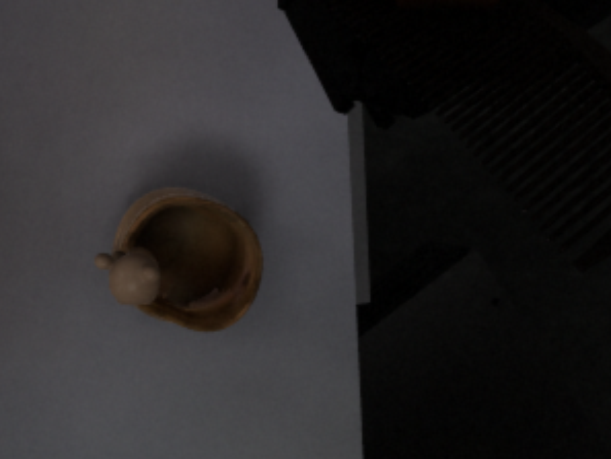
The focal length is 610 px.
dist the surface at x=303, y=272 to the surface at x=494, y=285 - 35 cm
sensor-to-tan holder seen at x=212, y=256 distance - 40 cm
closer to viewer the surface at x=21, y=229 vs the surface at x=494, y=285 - the surface at x=21, y=229
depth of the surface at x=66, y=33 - 38 cm
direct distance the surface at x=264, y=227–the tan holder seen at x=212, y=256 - 4 cm
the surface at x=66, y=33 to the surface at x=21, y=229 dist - 13 cm
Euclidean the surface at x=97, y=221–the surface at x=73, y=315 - 6 cm
